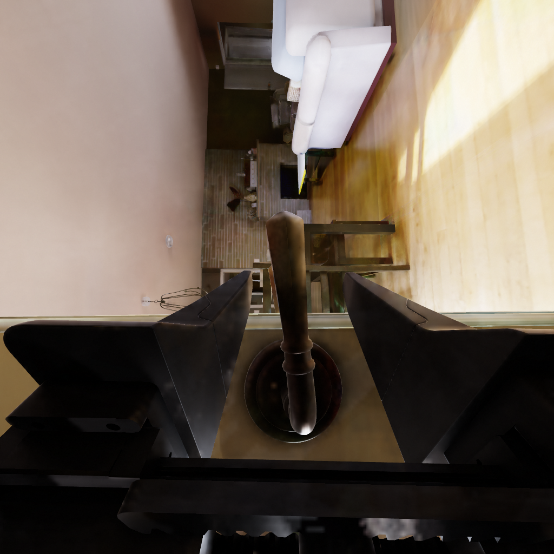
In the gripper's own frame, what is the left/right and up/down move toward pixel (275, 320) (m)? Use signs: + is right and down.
-0.013, +0.050
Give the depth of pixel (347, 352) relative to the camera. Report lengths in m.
0.152
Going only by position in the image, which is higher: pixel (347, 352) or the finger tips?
the finger tips
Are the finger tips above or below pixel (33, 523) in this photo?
above
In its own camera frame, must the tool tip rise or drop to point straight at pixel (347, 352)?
down
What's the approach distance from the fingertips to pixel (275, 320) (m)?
0.025
